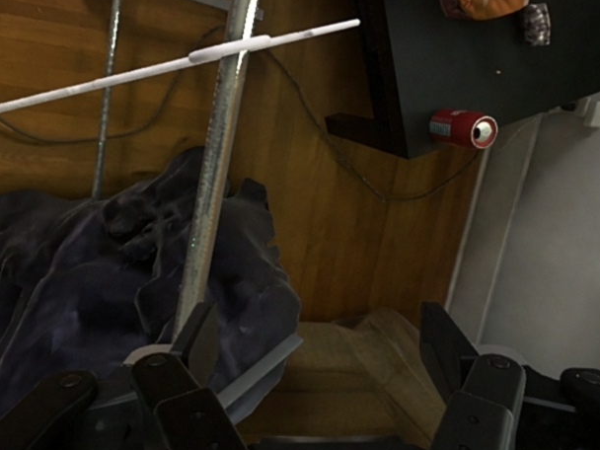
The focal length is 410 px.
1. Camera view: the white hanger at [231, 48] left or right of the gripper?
left
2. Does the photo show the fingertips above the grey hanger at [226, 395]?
yes
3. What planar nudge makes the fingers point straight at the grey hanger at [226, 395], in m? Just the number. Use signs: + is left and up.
0.092, -0.239
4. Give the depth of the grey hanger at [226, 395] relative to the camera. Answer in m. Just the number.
0.480
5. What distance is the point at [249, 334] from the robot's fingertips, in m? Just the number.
0.425
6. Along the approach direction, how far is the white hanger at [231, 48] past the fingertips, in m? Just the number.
0.110
